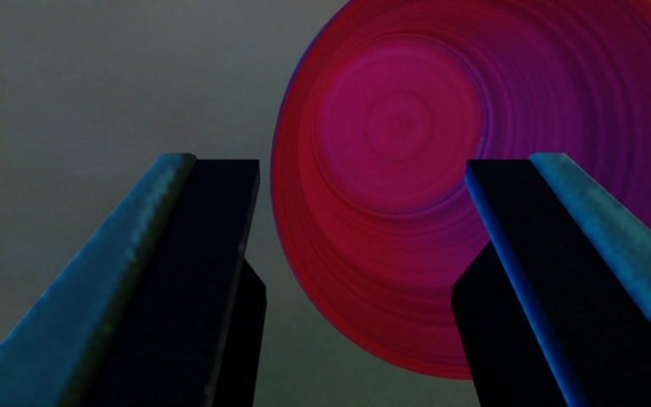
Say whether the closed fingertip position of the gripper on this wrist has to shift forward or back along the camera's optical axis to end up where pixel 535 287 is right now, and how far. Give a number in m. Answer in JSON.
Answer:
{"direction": "back", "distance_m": 0.027}

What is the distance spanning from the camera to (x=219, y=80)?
0.656 feet

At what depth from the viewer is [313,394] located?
228mm

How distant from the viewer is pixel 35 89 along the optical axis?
19.5 centimetres

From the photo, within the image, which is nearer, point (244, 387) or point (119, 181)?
point (244, 387)

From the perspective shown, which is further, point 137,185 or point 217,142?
point 217,142

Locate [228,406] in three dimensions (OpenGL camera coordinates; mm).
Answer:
(-9, -20, -60)

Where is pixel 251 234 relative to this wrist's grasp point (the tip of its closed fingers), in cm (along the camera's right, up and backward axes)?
(-3.0, -0.6, -13.4)

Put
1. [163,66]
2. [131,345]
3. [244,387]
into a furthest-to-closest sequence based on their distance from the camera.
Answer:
[163,66] > [244,387] > [131,345]

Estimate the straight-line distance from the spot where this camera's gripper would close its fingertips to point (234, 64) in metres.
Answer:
0.135

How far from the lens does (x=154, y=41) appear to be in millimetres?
195

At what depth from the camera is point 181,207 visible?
6.3 centimetres

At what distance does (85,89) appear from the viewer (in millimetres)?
196

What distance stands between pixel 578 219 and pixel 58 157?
178mm

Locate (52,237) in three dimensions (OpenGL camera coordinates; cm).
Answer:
(-9.0, -1.1, -20.5)

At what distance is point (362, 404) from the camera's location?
23.1 centimetres

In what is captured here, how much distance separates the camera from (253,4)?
7.71 inches

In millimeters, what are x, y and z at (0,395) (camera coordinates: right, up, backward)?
(-20, -12, -39)

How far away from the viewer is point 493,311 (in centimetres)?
7.1

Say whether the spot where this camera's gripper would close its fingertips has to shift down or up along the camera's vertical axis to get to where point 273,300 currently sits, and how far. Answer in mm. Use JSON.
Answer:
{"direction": "down", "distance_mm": 29}

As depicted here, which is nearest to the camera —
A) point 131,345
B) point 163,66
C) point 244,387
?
point 131,345

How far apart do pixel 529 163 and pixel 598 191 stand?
0.010 m

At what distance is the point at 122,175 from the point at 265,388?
91mm

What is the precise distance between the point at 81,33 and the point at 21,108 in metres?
0.030

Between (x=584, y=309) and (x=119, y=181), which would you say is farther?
(x=119, y=181)

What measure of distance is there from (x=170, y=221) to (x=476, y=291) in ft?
0.126
